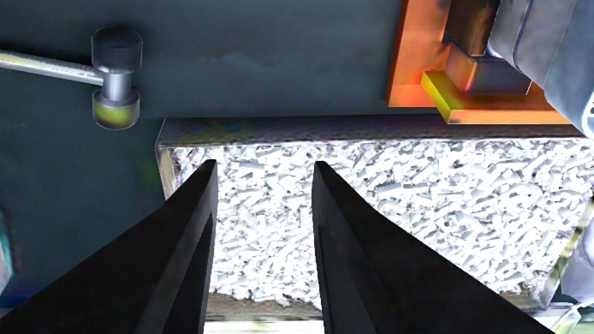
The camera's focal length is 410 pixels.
Looking down the gripper's axis, the fingertips are behind the spot at pixel (x=306, y=172) by 4.7 inches.
For the fingers to line up with the spot at pixel (x=306, y=172), the hand should shift 1.1 inches to the right.
In the pointing direction, the distance still to close between the jaws and the spot at pixel (x=437, y=220) is 4.7 inches.
The spot at pixel (x=437, y=220) lies to the gripper's right.
